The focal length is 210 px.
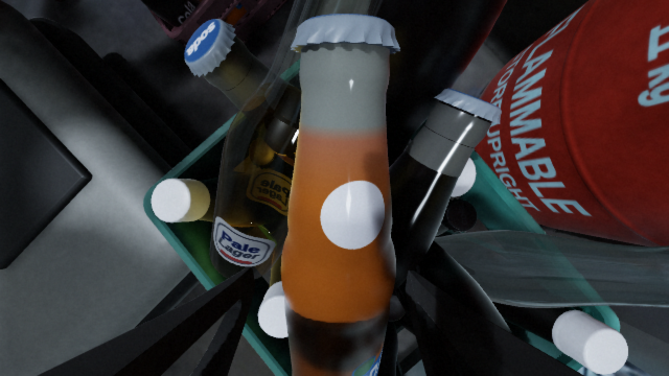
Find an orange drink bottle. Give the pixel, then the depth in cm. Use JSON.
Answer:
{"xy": [336, 250], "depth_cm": 6.7}

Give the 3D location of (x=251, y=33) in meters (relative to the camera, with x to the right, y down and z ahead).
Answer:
(-0.158, -0.294, 0.399)

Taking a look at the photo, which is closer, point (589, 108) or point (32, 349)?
point (589, 108)

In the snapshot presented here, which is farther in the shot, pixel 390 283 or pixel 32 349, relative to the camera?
pixel 32 349

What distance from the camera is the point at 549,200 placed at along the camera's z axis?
9.63 inches

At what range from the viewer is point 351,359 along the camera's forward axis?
86 millimetres

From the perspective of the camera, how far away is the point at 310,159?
0.204 feet

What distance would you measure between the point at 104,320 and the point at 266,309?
0.817 ft

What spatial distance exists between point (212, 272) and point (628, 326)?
1.483ft

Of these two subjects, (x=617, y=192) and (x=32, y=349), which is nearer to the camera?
(x=617, y=192)

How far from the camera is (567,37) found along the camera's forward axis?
205 mm

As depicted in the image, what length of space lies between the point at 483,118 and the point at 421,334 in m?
0.096

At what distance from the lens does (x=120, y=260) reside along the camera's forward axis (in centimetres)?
23.1

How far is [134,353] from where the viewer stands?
0.162 feet

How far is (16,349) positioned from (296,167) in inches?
16.84

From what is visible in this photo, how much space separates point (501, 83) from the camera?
28.8 centimetres

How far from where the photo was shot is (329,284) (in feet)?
0.232

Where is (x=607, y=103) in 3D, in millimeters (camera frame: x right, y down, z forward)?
(212, -65, 163)
